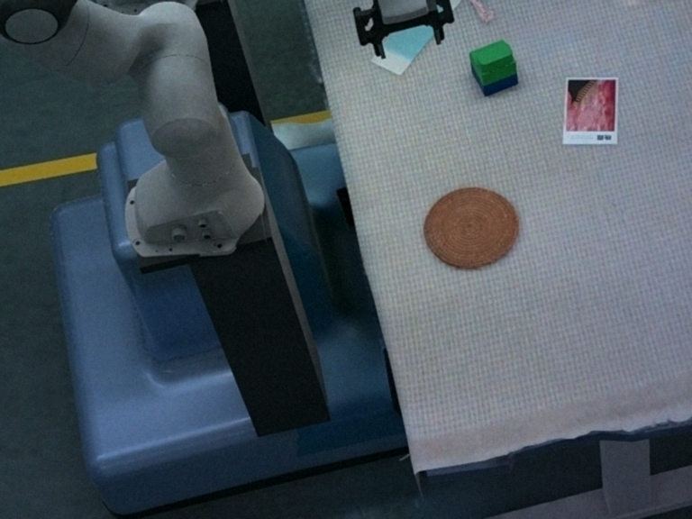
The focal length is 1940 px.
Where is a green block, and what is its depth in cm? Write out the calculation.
Pixel: (501, 61)
Edges: (487, 45), (500, 79)
Apparent span = sqrt((500 - 487)**2 + (79 - 45)**2) = 36 px
Physical span ~ 6.5 cm
Depth = focal length * physical span / apparent span = 1940 * 6.5 / 36 = 350.3 cm
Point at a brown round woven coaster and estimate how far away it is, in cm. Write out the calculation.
Pixel: (479, 230)
Edges: (423, 227), (518, 227)
Apparent span = 518 - 423 = 95 px
Physical span ~ 16.0 cm
Depth = focal length * physical span / apparent span = 1940 * 16.0 / 95 = 326.7 cm
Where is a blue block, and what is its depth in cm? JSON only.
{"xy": [514, 78], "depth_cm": 337.0}
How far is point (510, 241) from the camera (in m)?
3.210
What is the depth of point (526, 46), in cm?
342.8
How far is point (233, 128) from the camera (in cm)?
346.5
